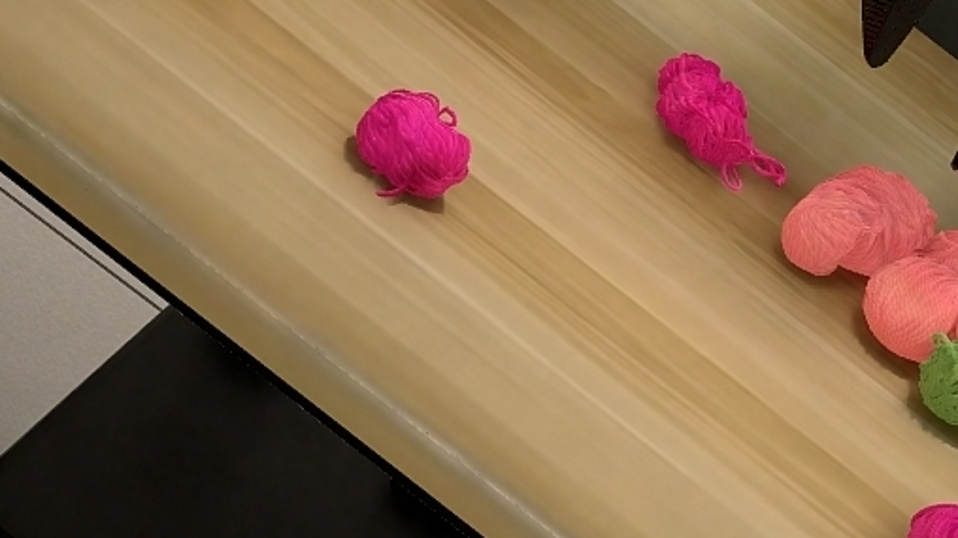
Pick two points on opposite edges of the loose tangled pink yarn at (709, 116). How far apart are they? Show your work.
Real size ≈ 6.8 cm
Endpoints: (665, 65), (758, 173)
Apparent size = √((758 - 665)² + (173 - 65)²) = 143 px
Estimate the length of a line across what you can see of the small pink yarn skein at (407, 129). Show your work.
Real size ≈ 5.0 cm
Endpoints: (391, 90), (435, 197)
Apparent size = √((435 - 391)² + (197 - 90)²) = 116 px
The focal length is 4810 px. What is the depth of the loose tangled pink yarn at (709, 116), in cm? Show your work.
Depth = focal length · real size / apparent size = 4810 · 6.8 / 143 = 228.7 cm
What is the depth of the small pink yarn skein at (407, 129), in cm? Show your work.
Depth = focal length · real size / apparent size = 4810 · 5.0 / 116 = 207.3 cm
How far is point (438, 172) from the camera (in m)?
2.090
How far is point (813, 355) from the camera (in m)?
2.191
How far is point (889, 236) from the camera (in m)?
2.247
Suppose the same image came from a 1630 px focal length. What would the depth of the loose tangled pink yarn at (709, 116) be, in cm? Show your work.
Depth = focal length · real size / apparent size = 1630 · 6.8 / 143 = 77.5 cm
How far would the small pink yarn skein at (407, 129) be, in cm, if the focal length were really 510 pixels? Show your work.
Depth = focal length · real size / apparent size = 510 · 5.0 / 116 = 22.0 cm
